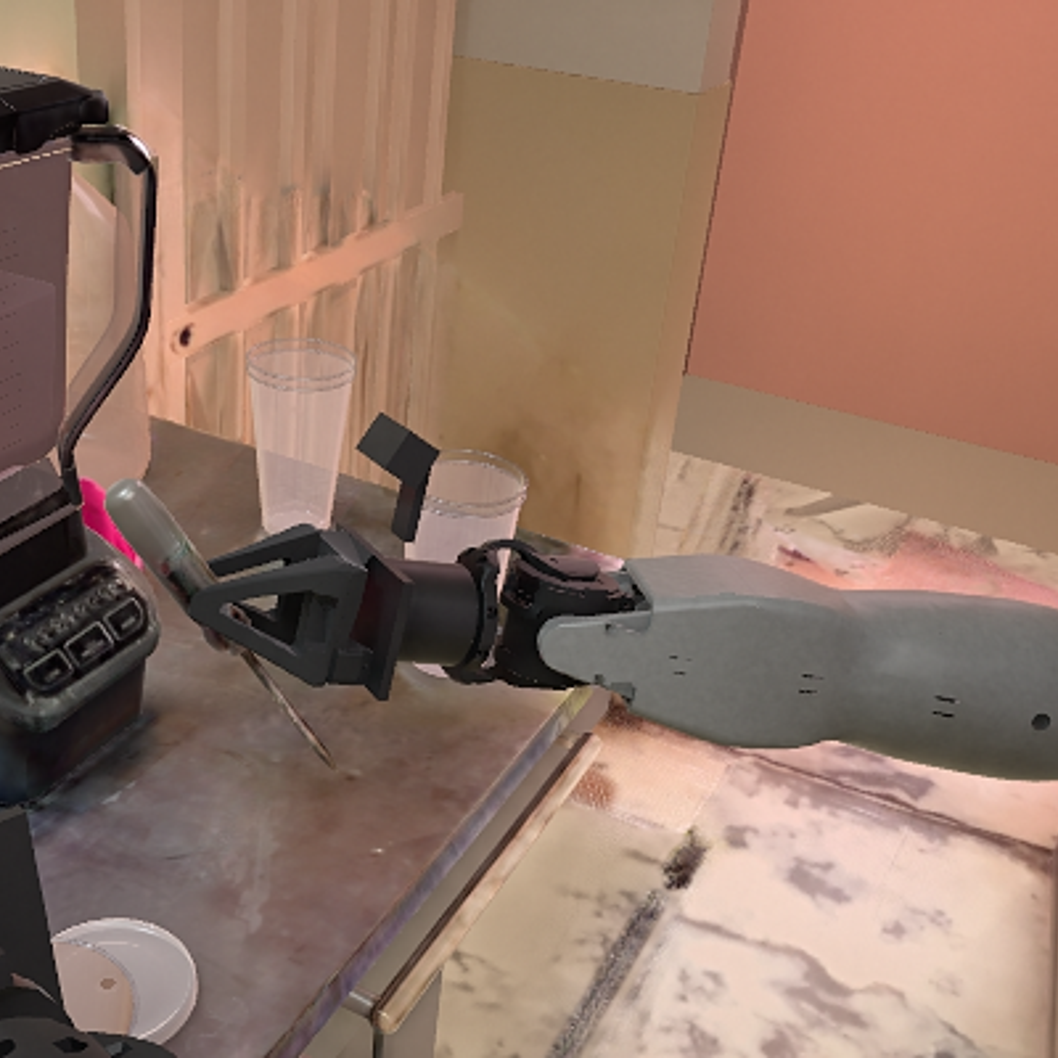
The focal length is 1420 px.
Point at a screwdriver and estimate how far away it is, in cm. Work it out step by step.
Pixel: (133, 503)
Endpoints: (115, 484), (196, 592)
Apparent span = √((196 − 115)² + (592 − 484)²) = 135 px
Real span ≈ 6.9 cm
Depth = focal length × real span ÷ apparent span = 1420 × 6.9 ÷ 135 = 72.6 cm
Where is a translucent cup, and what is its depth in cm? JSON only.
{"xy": [445, 485], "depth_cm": 109.5}
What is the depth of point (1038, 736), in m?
0.786
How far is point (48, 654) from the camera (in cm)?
90.5
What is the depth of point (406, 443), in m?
0.723
